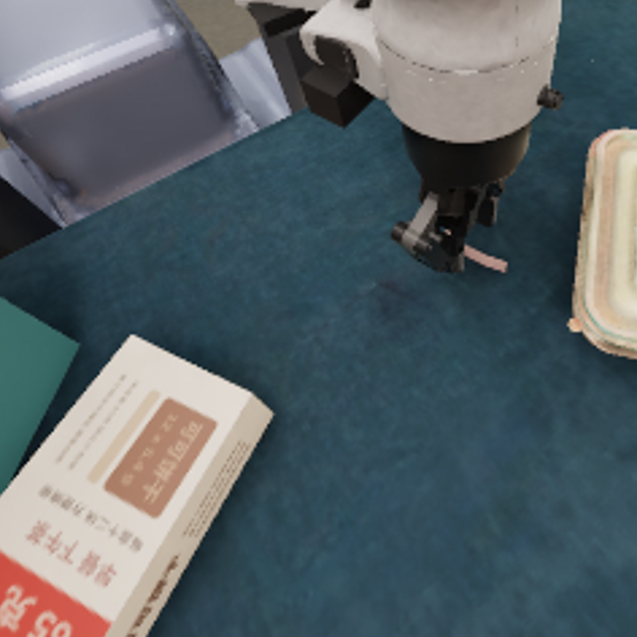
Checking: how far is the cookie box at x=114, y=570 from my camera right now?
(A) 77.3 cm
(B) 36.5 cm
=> B
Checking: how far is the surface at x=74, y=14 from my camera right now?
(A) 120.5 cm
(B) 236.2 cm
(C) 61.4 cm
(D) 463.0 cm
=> C
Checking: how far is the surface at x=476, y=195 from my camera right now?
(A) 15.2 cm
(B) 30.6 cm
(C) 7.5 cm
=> B
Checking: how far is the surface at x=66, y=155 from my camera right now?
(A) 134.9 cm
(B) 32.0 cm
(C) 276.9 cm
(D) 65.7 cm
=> D
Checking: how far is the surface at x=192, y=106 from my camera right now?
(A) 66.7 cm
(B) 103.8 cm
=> A
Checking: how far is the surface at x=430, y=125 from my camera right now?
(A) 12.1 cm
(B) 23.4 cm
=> B
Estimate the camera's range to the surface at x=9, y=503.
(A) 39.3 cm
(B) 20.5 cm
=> A
